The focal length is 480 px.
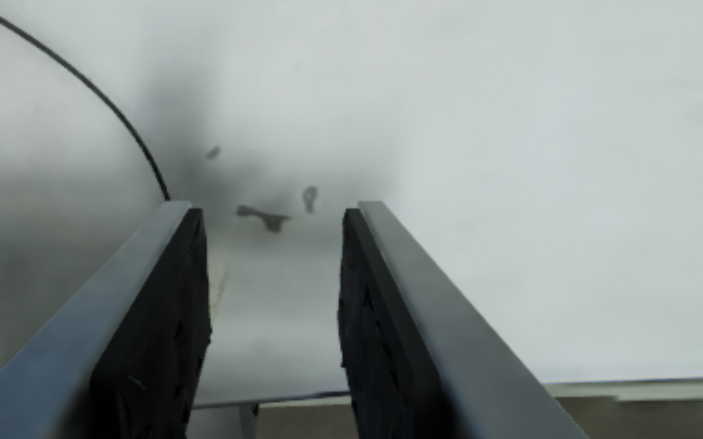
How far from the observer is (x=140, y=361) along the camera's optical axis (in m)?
0.040

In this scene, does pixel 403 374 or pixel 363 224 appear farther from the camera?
pixel 363 224

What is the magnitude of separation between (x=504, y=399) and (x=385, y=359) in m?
0.012

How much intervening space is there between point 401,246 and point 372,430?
22 mm

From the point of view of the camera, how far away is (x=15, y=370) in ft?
0.104

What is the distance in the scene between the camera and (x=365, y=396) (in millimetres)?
54

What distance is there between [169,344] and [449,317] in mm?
29

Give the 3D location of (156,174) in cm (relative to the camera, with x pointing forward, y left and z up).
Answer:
(20.0, 8.5, 1.9)

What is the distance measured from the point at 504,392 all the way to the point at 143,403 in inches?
1.18

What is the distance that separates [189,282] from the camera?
6.1cm

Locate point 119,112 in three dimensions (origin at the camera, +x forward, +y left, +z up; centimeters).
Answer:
(18.8, 9.6, 4.4)

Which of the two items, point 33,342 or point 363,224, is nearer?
point 33,342

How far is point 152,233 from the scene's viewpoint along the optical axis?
0.060m

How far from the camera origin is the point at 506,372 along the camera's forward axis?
3.7cm

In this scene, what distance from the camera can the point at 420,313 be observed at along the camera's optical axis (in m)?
0.045

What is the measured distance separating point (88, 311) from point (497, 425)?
0.113 feet

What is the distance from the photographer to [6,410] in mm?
28

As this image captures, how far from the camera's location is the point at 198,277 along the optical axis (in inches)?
2.70

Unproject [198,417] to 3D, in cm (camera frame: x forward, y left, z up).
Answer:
(73.2, 24.9, -32.3)
